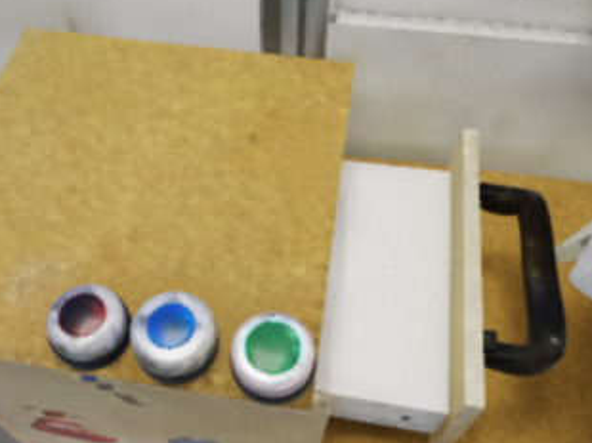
**Question:** Guess how far the dark red button at (84,317) is from the lens. [mm] Just the number.
**Answer:** 483

**Question:** So how far is the dark red button at (84,317) from the spot at (281,327), in mm? Just the number.
**Answer:** 159

**Question:** Is the blue button at (170,365) located more distant from the camera compared to the spot at (438,430)? Write 1 for yes and 0 for no.
**Answer:** 0

**Question:** Of the green button at (298,384) and the spot at (363,333), which lies nearer to the camera?
**Answer:** green button at (298,384)

**Question:** Depth of the drawer at (369,352) from the viewer, in mm? Just the number.
**Answer:** 639

**Question:** Depth to the spot at (186,167), please. [mm] Just the number.
**Answer:** 623

**Question:** At what distance from the camera does the spot at (337,365) appear, in mm? Just the number.
**Answer:** 630

**Question:** Which of the spot at (266,195) or the spot at (281,327) is the shorter distance from the camera?
**Answer:** spot at (281,327)

